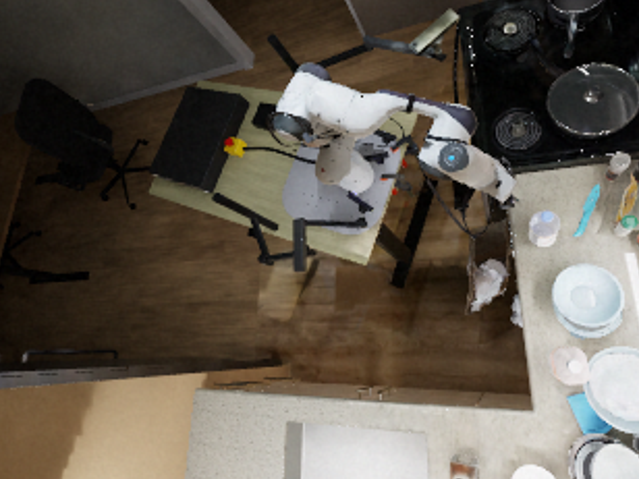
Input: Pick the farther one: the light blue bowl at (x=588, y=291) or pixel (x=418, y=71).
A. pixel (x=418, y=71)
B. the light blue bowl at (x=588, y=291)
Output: A
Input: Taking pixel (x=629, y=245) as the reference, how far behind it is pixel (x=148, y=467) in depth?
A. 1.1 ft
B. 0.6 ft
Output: A
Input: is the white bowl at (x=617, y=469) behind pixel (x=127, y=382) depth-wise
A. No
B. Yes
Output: A
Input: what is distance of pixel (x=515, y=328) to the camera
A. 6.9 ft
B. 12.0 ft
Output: A
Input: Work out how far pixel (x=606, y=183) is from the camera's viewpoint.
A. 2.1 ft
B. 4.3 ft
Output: B
